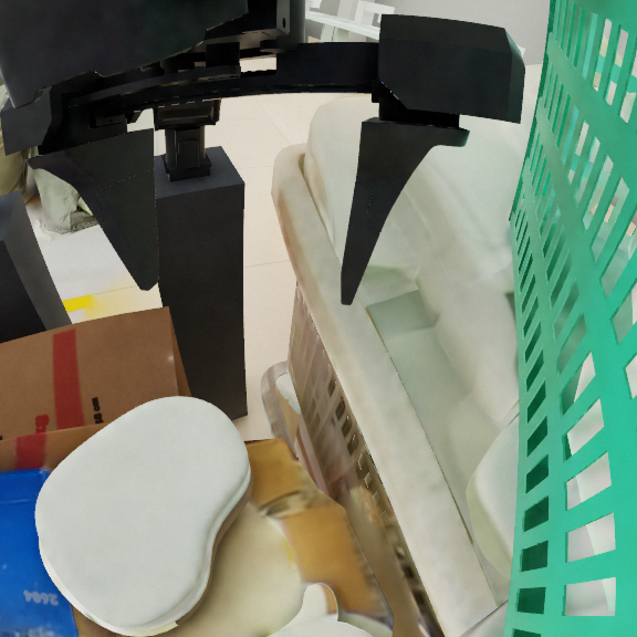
Question: Next, the distance between the spot at pixel (x=29, y=407) and the spot at pixel (x=596, y=429). Answer in metres. Roughly is fine.
Answer: 0.47 metres

Question: Looking at this photo, what's the depth of the spot at pixel (x=331, y=441)? Answer in metres. Roughly is fine.
Answer: 0.42 metres

Question: In the actual world, the spot at pixel (x=394, y=341) is how far from the spot at pixel (x=290, y=86)? Answer in metres. Roughly is fine.
Answer: 0.19 metres

Question: Along the viewing direction, how far away is the spot at pixel (x=630, y=351)? Answer in metres. Roughly is fine.
Answer: 0.06 metres

Question: How much deeper does the spot at pixel (x=29, y=407) sit in the image than the spot at pixel (x=290, y=86)? Answer in metres. Roughly is fine.
Answer: 0.22 metres

